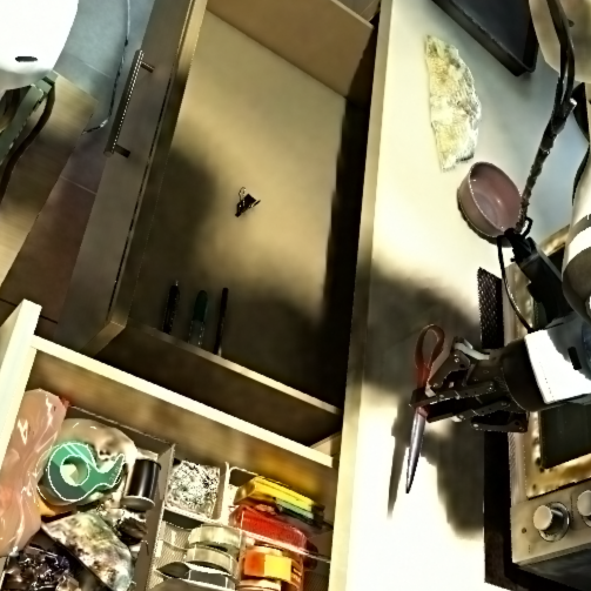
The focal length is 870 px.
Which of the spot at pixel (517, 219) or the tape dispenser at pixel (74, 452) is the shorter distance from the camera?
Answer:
the tape dispenser at pixel (74, 452)
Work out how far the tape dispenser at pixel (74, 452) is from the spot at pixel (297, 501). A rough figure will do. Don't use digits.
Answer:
thirty centimetres
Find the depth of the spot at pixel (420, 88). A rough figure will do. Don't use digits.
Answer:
one hundred thirty-four centimetres
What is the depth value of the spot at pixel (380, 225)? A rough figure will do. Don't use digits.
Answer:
one hundred fourteen centimetres
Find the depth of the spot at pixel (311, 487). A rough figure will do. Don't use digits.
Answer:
one hundred six centimetres
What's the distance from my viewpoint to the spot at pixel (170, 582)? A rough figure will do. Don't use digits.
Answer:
ninety-one centimetres
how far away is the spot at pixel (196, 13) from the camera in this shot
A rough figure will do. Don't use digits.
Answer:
one hundred sixteen centimetres
